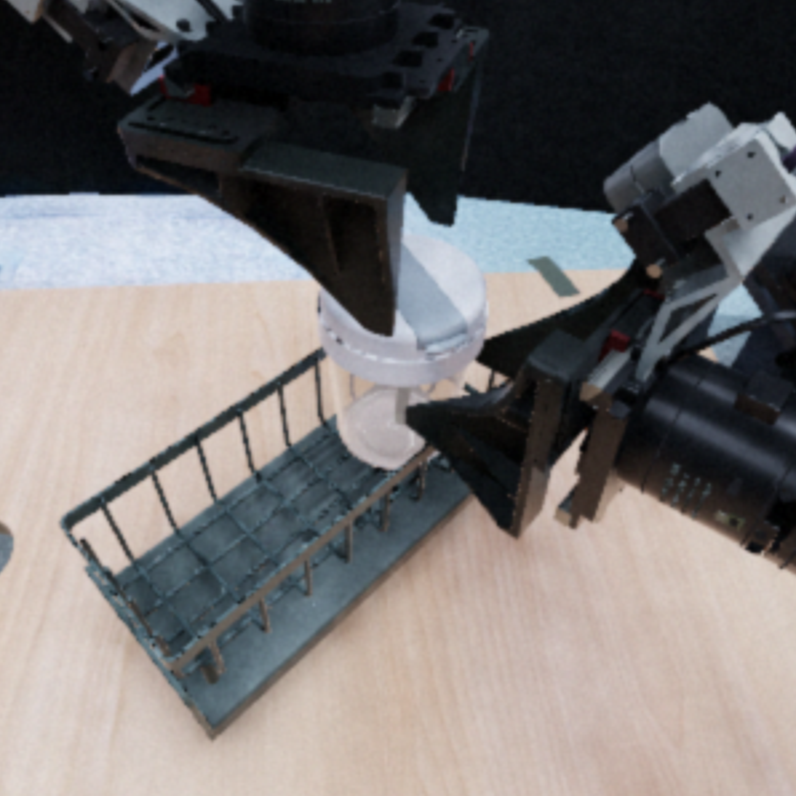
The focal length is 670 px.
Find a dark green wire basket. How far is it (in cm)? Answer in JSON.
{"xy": [348, 527], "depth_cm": 32.1}
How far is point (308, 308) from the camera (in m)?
0.55
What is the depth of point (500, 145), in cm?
133.2
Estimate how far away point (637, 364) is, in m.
0.23
